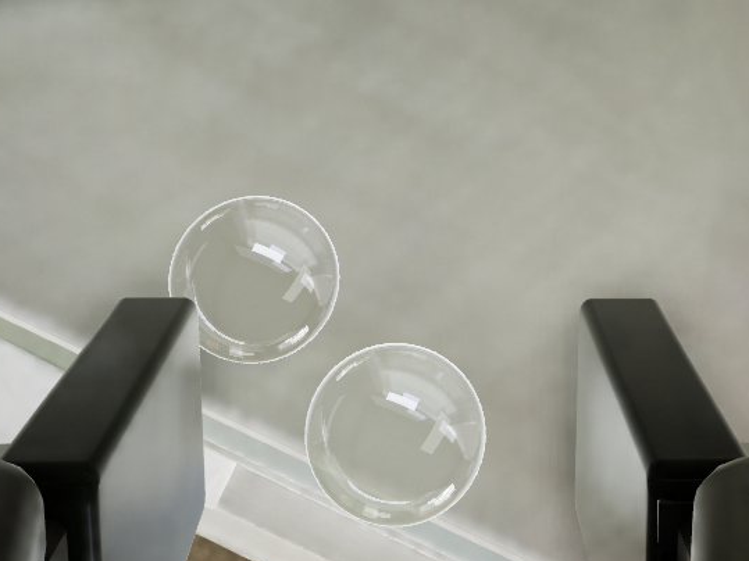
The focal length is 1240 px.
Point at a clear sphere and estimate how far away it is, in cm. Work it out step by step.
Pixel: (403, 399)
Opposite edges: (395, 343), (395, 526)
Size in pixels = 526 − 343 = 183 px
Real size ≈ 1.9 cm
Depth = focal length × real size ÷ size in pixels = 1240 × 1.9 ÷ 183 = 12.9 cm
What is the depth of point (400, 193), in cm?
14.6
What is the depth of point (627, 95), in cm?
15.0
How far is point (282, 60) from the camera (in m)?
0.15
